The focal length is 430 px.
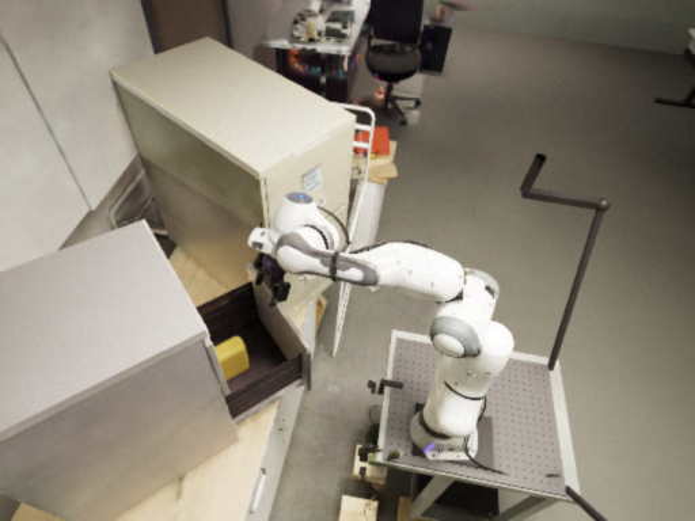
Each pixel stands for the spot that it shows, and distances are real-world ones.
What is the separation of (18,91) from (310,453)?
1939 mm

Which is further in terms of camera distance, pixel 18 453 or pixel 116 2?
pixel 116 2

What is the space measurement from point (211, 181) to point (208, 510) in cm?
98.0

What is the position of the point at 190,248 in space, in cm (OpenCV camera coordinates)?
(-65.9, -4.9, 182.9)

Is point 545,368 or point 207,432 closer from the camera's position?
point 207,432

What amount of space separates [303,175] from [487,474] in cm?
109.4

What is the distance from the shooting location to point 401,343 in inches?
65.65

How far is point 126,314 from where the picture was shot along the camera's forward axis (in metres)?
0.915

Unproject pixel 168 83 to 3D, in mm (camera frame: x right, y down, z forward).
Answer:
(-550, -545, 1339)

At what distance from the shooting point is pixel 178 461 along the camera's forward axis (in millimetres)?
1254

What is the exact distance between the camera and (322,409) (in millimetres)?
2397

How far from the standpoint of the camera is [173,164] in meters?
1.442

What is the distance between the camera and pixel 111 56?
1369 millimetres

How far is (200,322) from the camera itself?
91.4 cm

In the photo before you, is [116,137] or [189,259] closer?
[116,137]

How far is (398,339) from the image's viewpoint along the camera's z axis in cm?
167.8

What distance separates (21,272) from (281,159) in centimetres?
64.7
